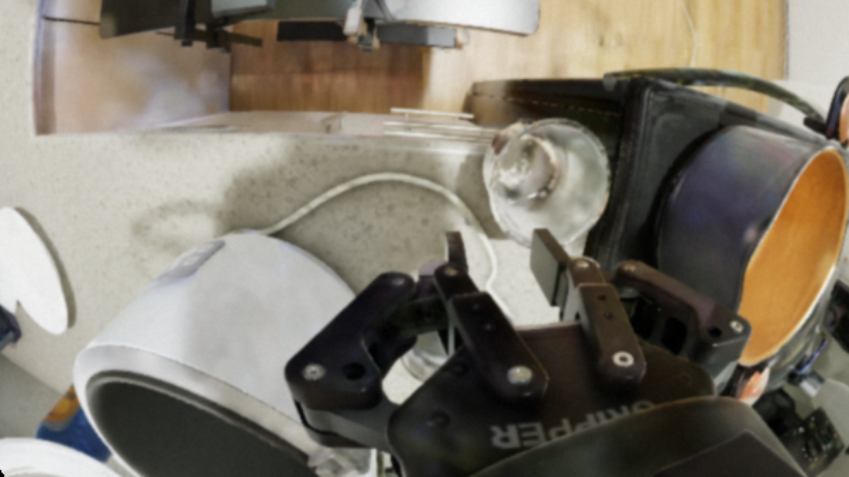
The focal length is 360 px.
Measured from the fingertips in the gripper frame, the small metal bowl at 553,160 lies 91 mm right, 7 mm up and 180 mm forward.
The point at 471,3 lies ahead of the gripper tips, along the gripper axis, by 231 mm.
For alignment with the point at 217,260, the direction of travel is left.
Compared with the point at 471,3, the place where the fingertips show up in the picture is lower.
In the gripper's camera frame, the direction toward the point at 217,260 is down.
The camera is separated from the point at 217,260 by 258 mm.
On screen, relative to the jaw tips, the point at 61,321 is lower.
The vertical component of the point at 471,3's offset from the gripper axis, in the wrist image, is 169 mm up.
